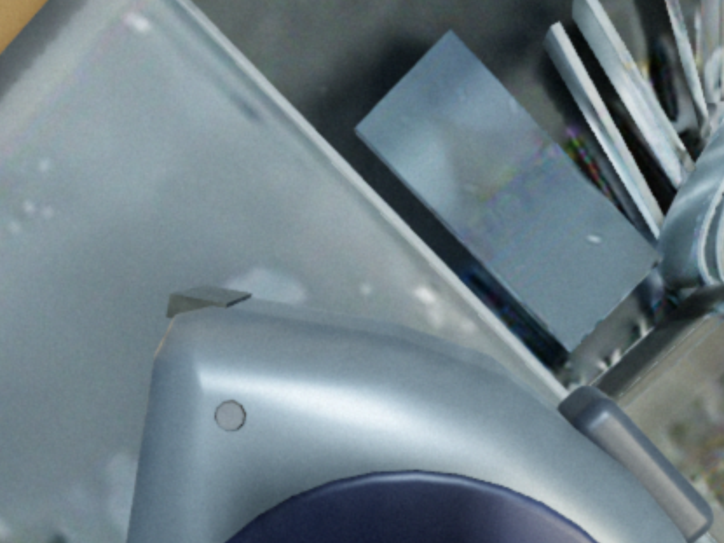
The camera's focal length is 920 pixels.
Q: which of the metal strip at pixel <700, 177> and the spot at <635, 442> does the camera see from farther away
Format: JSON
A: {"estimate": "metal strip at pixel <700, 177>"}
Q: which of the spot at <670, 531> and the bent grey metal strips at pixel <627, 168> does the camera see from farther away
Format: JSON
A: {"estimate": "bent grey metal strips at pixel <627, 168>"}
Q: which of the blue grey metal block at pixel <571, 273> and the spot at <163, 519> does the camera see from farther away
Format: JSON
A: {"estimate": "blue grey metal block at pixel <571, 273>"}
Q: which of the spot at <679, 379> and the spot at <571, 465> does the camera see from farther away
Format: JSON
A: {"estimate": "spot at <679, 379>"}
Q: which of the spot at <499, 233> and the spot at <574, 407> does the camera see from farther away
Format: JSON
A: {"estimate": "spot at <499, 233>"}
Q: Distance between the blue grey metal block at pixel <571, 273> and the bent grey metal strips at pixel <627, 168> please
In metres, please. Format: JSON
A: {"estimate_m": 0.058}
